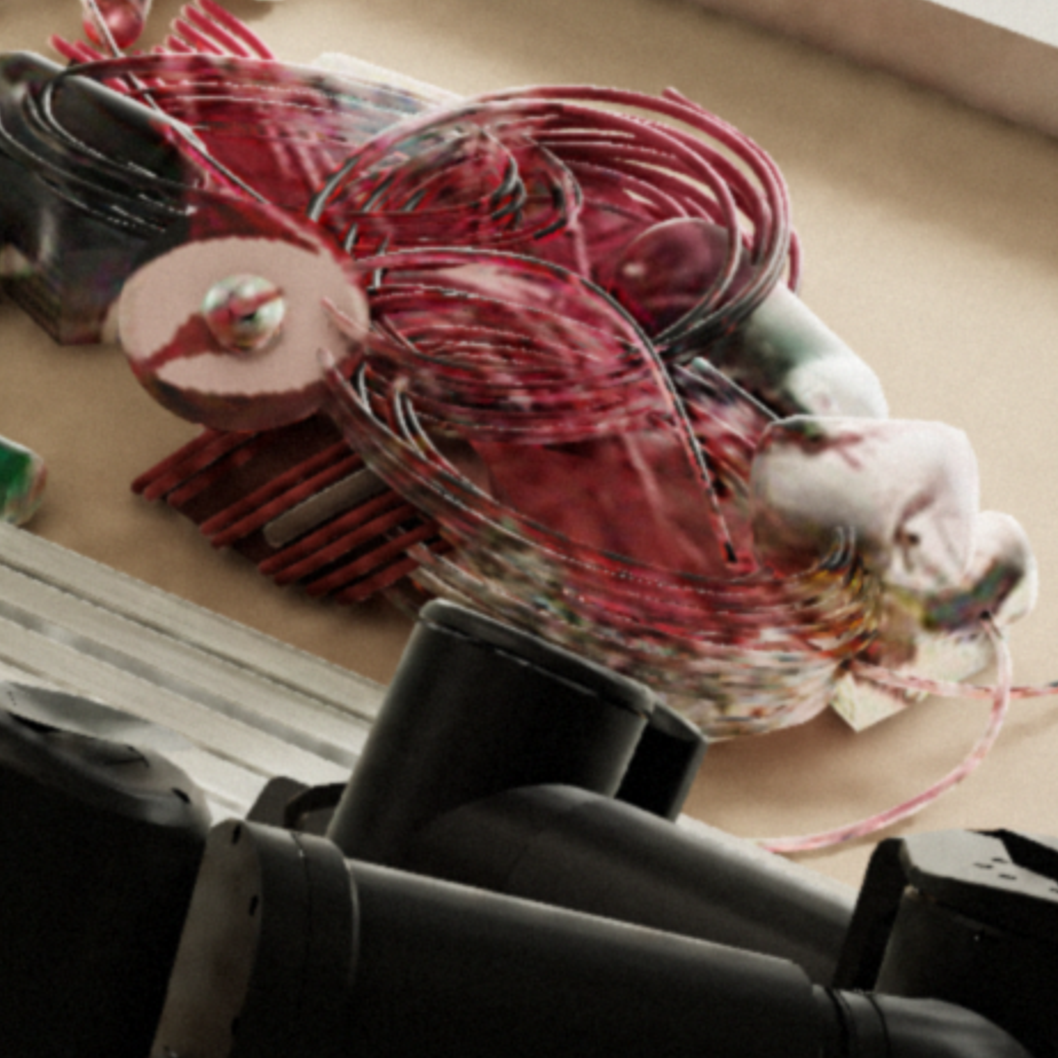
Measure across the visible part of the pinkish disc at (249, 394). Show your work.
Actual span ≈ 15.8 cm
Edges: (187, 213), (320, 597)
Apparent span = √((320 - 187)² + (597 - 213)²) = 406 px
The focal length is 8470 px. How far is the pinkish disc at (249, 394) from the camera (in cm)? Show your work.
Distance from the camera = focal length × actual span / apparent span = 8470 × 15.8 / 406 = 329.6 cm
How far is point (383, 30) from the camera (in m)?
3.564
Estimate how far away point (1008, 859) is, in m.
2.379
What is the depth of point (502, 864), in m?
2.513
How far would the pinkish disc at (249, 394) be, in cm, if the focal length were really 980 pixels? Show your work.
Distance from the camera = focal length × actual span / apparent span = 980 × 15.8 / 406 = 38.1 cm
